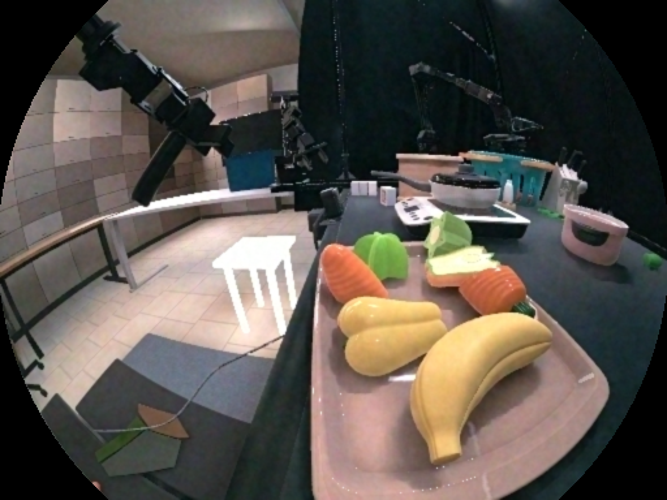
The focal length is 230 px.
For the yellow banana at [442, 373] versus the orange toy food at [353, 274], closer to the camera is the yellow banana.
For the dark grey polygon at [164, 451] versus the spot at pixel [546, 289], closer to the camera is the spot at pixel [546, 289].
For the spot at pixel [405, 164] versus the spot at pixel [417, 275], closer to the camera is the spot at pixel [417, 275].
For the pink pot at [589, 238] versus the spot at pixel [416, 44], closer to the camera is the pink pot at [589, 238].
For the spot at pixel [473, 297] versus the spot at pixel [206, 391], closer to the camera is the spot at pixel [473, 297].
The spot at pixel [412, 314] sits 109 millimeters from the camera.
